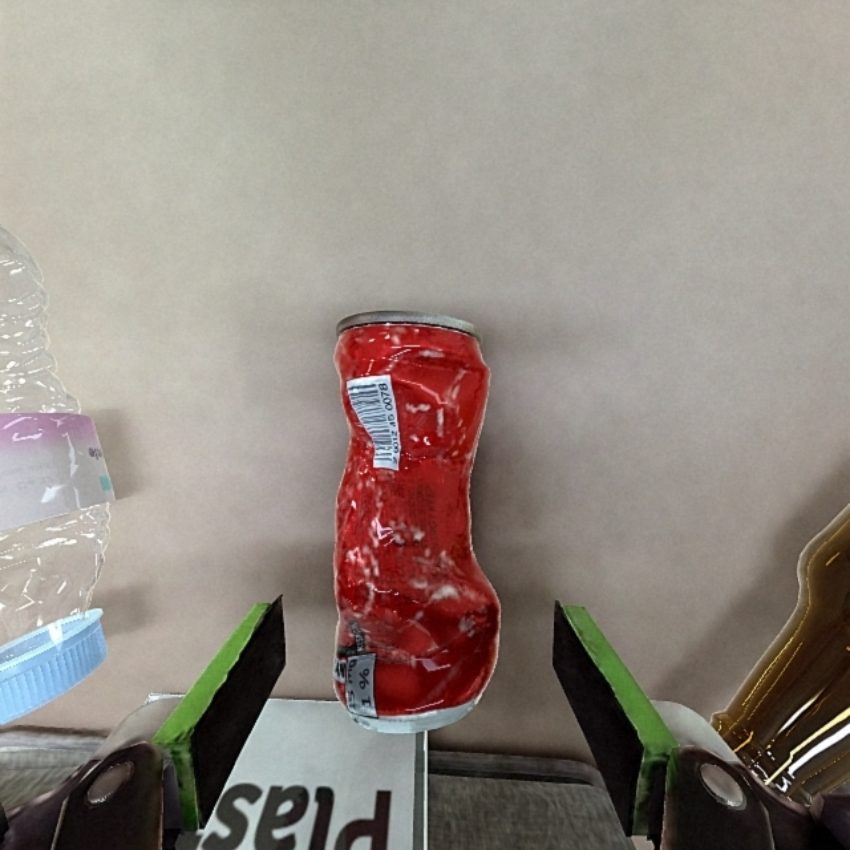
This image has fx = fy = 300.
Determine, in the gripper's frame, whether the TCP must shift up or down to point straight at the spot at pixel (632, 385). It's up.
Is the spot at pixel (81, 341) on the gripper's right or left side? For the spot at pixel (81, 341), it's left.
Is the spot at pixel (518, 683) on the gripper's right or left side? Pretty sure it's right.
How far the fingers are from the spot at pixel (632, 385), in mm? I'd put it at 126 mm.
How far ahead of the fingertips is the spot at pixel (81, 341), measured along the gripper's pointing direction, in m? 0.038 m.
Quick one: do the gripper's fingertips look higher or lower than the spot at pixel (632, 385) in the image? The gripper's fingertips are lower in the image.
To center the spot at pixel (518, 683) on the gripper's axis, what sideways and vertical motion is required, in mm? Shift 44 mm right and 55 mm down.
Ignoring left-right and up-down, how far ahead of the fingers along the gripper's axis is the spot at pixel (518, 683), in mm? 19 mm more.
